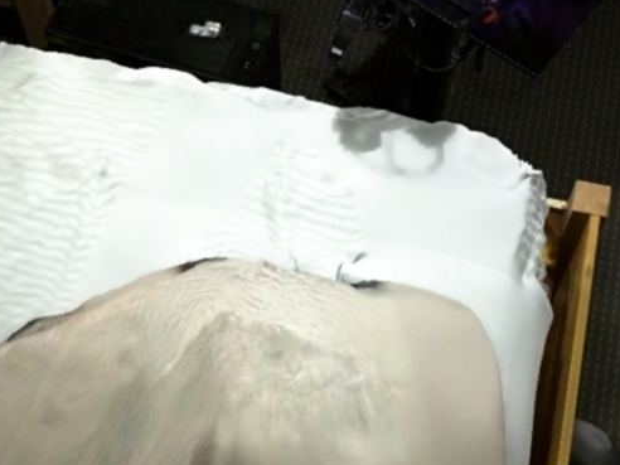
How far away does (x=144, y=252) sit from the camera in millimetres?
1921

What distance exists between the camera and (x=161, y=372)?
1724mm

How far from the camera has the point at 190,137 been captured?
2024 millimetres

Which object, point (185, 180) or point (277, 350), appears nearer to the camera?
point (277, 350)

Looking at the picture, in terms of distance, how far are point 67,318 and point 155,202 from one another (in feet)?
0.798

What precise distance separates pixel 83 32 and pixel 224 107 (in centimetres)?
105.3

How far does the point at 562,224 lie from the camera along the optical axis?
89.09 inches

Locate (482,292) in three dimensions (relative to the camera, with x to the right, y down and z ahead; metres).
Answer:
(0.271, 0.095, 1.900)

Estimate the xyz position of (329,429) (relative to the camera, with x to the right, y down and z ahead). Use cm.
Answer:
(2.8, 27.7, 169.8)

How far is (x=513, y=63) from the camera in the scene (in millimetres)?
2629

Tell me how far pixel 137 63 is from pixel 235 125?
3.352 feet

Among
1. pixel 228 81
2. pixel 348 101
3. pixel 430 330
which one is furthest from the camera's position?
pixel 348 101

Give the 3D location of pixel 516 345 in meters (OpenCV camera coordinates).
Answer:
(0.329, 0.181, 1.924)

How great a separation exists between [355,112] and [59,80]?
1.705 ft

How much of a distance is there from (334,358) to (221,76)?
4.396ft

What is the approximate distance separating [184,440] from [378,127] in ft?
2.211

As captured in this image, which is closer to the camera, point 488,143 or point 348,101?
point 488,143

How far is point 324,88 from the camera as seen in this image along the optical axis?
11.246ft

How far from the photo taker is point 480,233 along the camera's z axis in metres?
1.939

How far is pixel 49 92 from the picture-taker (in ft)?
6.797

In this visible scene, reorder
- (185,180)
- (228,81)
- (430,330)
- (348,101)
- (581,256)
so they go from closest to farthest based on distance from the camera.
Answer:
(430,330) < (185,180) < (581,256) < (228,81) < (348,101)

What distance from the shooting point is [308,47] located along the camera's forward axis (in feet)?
11.636

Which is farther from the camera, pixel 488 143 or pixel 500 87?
pixel 500 87
